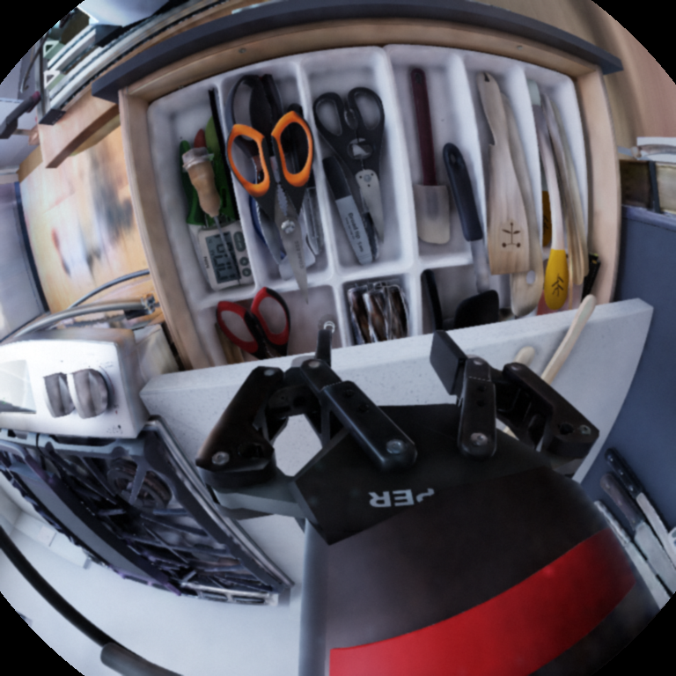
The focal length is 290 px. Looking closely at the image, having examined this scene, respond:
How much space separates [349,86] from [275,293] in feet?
0.902

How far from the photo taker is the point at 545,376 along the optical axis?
255 millimetres

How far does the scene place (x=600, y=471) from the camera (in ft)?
1.157

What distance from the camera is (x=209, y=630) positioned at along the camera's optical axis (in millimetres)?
413

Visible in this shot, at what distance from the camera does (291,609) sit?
18.59 inches

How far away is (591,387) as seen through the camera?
283mm

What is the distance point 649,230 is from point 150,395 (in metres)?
0.679

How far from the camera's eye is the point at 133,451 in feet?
0.813

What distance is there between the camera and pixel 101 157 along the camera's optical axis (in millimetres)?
815

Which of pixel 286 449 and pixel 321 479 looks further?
pixel 286 449

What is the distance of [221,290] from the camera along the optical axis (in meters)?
0.357

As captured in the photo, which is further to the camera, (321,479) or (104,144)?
(104,144)

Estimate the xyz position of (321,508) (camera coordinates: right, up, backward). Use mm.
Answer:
(-4, -41, -62)

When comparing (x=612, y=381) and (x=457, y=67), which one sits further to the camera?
(x=612, y=381)

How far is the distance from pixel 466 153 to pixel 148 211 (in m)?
0.380

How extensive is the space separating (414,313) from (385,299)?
0.137 ft

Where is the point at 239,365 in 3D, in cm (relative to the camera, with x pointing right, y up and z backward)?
(-10.1, -2.8, -28.6)
